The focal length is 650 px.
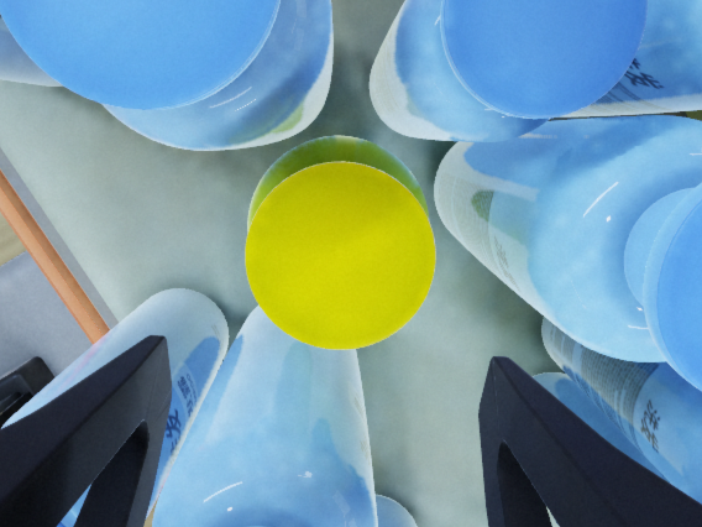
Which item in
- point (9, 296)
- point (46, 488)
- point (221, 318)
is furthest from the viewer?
point (9, 296)

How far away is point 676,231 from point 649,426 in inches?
5.21

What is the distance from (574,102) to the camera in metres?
0.132

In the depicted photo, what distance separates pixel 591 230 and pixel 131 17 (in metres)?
0.102

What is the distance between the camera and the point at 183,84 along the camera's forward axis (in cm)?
10.3

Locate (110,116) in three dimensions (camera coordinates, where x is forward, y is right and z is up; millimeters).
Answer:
(314, -116, 70)

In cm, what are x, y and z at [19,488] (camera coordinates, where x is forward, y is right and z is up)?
(6.3, -3.3, -2.2)

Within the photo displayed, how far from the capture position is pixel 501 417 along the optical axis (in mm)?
104

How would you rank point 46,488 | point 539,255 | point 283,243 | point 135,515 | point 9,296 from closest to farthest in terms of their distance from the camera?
point 46,488 < point 135,515 < point 283,243 < point 539,255 < point 9,296

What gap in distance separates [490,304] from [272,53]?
9.01 inches

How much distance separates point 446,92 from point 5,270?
1.096 meters

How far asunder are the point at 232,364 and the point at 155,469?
123 mm

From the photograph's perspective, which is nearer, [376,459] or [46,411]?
[46,411]

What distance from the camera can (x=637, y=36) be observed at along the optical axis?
13.0 cm

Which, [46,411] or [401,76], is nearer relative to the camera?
[46,411]

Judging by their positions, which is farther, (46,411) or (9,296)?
(9,296)

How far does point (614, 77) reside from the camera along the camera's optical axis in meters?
0.131

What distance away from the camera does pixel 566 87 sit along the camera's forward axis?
0.131 metres

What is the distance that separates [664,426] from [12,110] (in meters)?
0.308

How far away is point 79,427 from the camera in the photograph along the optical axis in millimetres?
77

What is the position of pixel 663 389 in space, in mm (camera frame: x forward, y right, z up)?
(218, 104, -42)

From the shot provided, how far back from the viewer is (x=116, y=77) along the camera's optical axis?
10.2 centimetres

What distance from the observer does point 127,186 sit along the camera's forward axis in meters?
0.320
